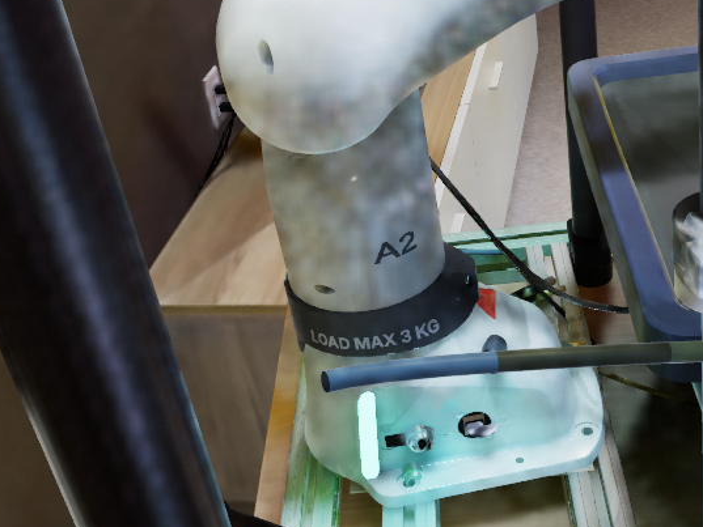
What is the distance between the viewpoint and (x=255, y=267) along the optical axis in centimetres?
155.0

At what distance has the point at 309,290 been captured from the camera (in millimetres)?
707

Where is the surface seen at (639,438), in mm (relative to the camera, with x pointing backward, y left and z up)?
(-815, -217, -132)

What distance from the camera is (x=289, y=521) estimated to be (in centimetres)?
75.1

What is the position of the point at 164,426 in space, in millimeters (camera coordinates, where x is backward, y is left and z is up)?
(-137, 24, -21)

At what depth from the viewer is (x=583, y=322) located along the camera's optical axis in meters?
0.881

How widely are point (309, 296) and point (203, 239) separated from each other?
0.953m

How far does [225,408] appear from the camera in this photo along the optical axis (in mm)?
1608

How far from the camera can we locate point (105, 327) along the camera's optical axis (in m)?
0.126

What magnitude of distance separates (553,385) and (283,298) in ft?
2.518

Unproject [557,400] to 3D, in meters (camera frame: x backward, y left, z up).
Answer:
(-0.744, -0.141, -0.094)

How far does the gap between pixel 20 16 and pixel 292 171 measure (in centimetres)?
57.4

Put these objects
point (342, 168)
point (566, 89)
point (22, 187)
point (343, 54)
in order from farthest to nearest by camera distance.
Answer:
point (566, 89) → point (342, 168) → point (343, 54) → point (22, 187)

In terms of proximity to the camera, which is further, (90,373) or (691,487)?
(691,487)

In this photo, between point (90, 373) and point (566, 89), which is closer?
point (90, 373)

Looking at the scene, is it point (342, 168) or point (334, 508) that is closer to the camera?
point (342, 168)

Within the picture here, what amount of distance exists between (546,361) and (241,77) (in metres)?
0.359

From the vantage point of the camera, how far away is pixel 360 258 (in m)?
0.677

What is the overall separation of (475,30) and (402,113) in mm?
111

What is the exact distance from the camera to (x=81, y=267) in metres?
0.121

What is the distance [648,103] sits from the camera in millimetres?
776

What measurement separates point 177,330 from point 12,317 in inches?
56.41

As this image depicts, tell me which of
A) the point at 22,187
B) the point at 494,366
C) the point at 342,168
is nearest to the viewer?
the point at 22,187
